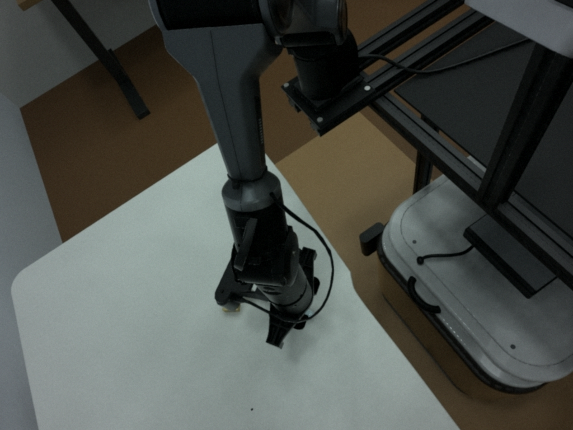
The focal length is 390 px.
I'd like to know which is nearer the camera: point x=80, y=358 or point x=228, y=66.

point x=228, y=66

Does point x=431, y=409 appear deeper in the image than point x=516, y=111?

yes

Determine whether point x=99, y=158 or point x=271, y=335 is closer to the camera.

point x=271, y=335

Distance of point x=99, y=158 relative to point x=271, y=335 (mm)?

1803 mm

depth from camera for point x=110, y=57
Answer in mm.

2048 mm

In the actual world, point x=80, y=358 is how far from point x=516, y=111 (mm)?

778 mm

